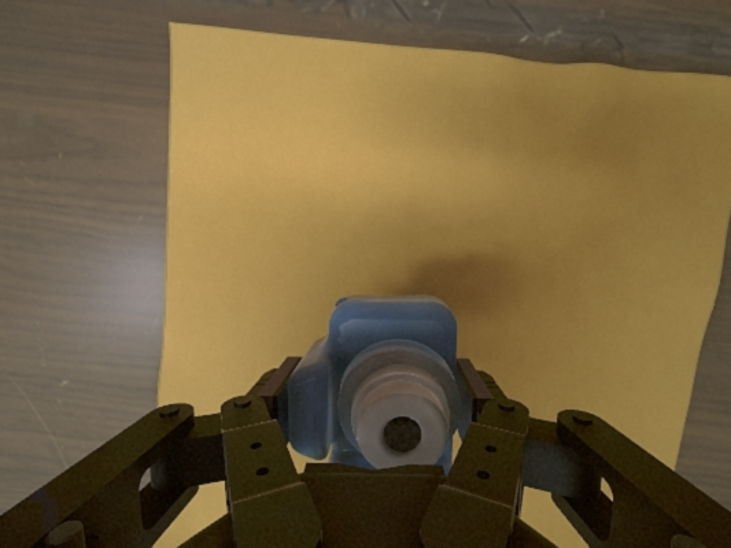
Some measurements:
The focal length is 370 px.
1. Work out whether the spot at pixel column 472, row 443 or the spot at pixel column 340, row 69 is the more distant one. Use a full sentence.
Of the spot at pixel column 472, row 443 and the spot at pixel column 340, row 69, the one farther from the camera is the spot at pixel column 340, row 69.
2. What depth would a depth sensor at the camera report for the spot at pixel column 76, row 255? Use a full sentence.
The depth of the spot at pixel column 76, row 255 is 0.210 metres.
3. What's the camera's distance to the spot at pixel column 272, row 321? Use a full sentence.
Measured from the camera, the spot at pixel column 272, row 321 is 0.208 metres away.
